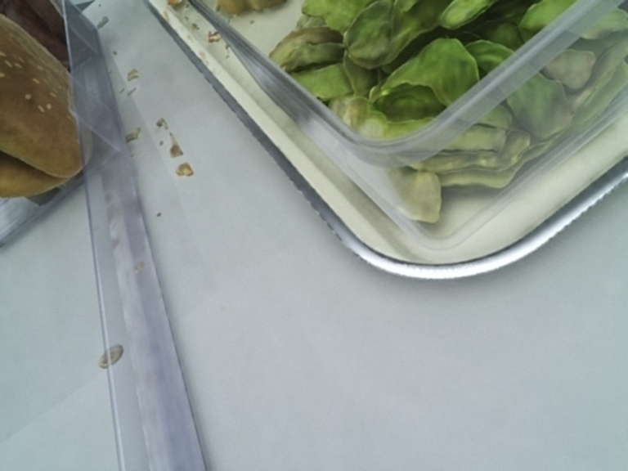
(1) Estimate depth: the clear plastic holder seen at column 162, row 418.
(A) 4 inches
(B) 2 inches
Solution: (A)
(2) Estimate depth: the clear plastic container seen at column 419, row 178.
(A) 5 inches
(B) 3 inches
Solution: (B)
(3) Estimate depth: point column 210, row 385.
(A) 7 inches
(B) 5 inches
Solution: (B)
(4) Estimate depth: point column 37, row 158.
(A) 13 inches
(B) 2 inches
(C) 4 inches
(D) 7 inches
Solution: (D)
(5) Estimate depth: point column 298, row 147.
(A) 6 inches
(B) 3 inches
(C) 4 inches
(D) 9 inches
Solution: (A)
